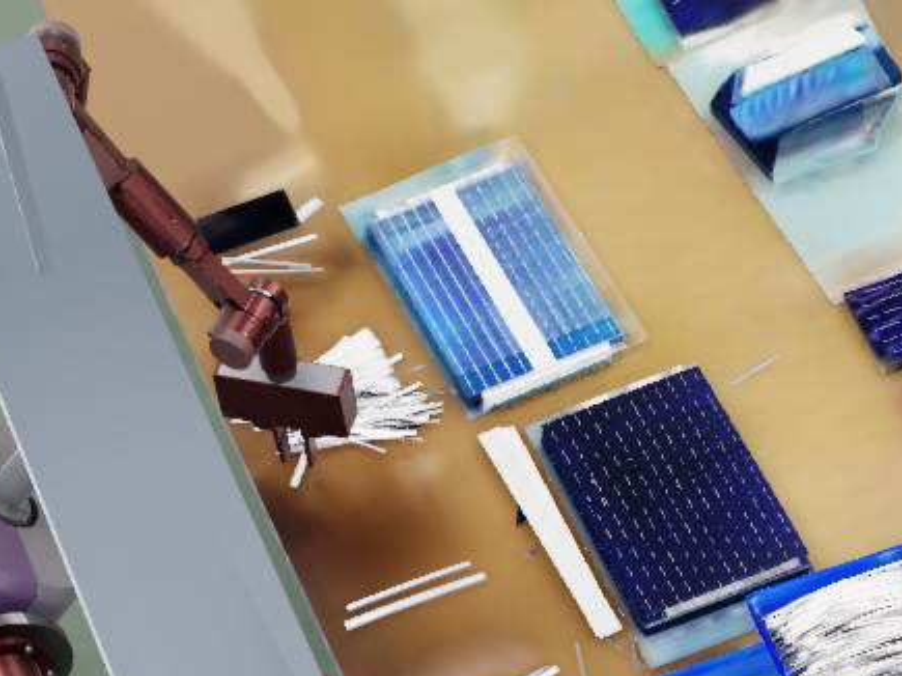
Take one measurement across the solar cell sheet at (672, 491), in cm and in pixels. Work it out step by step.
Real size ~ 21.2 cm
Endpoints: (599, 532), (748, 450)
Apparent size = sqrt((748 - 599)**2 + (532 - 450)**2) = 170 px
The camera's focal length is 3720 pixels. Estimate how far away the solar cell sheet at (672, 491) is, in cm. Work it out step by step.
Depth = focal length * real size / apparent size = 3720 * 21.2 / 170 = 463.9 cm
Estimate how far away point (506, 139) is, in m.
4.856
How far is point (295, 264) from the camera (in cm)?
478.1
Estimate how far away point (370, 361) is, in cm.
467.3
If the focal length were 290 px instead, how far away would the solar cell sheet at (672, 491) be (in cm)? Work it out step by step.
Depth = focal length * real size / apparent size = 290 * 21.2 / 170 = 36.2 cm
